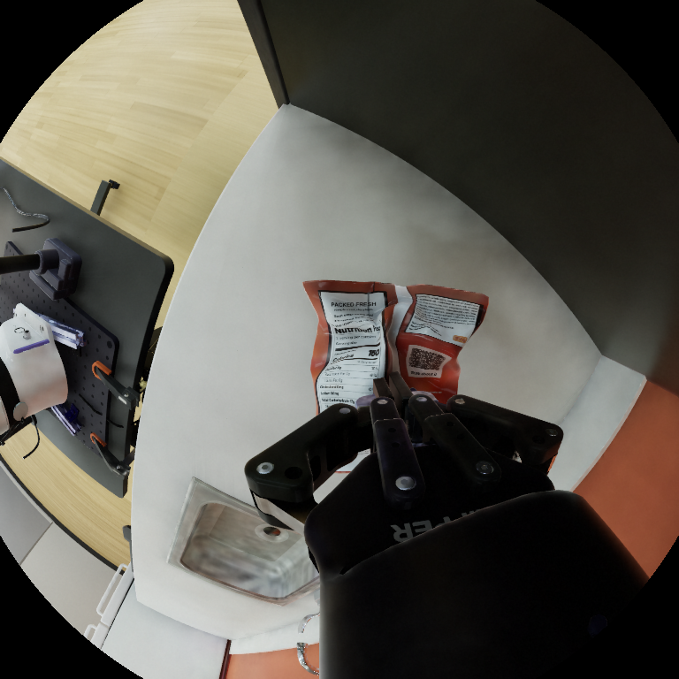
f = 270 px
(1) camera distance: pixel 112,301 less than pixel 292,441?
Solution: no
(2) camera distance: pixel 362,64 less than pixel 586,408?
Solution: yes
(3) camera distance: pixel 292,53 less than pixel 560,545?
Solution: no
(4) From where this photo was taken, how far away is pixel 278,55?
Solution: 13.2 cm
